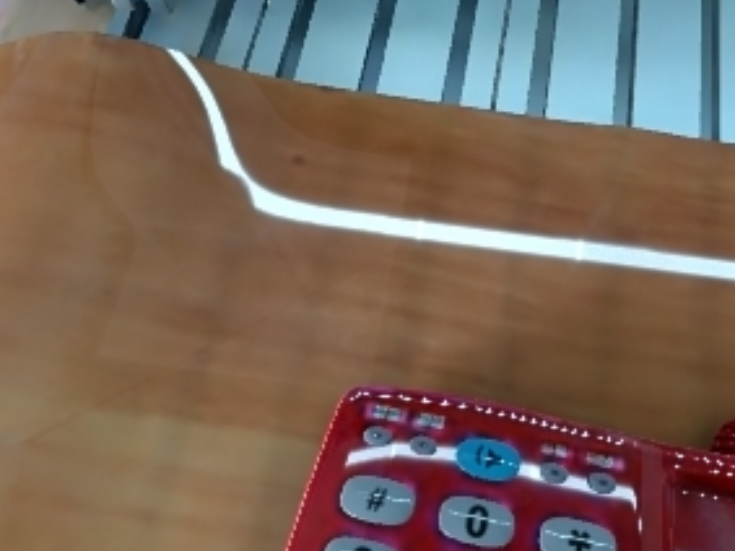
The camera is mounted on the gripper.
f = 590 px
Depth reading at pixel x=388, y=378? 22.9 cm
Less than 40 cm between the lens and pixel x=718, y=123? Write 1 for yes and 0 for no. 1
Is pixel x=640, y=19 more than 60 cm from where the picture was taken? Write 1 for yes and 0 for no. 0
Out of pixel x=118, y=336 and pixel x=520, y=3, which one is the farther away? Pixel x=520, y=3
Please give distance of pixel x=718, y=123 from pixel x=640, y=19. 6.8 cm
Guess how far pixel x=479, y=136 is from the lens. 27.3 cm
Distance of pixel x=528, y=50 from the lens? 29.3 cm
